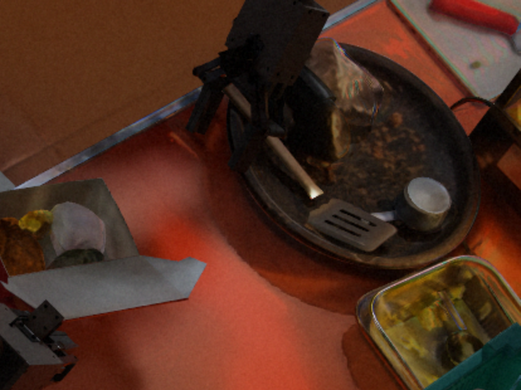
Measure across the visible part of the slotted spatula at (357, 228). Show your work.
Real span ≈ 9.7 cm
Endpoints: (317, 208), (383, 241)
Span in pixels = √((383 − 317)² + (241 − 208)²) = 74 px
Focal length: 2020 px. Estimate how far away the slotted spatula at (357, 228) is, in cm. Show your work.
Distance from the camera = focal length × real span / span in pixels = 2020 × 9.7 / 74 = 264.8 cm
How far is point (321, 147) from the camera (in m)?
2.573
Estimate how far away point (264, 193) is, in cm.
251.5
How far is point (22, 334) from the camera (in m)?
1.991
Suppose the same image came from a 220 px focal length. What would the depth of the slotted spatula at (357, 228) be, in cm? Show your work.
Distance from the camera = focal length × real span / span in pixels = 220 × 9.7 / 74 = 28.8 cm
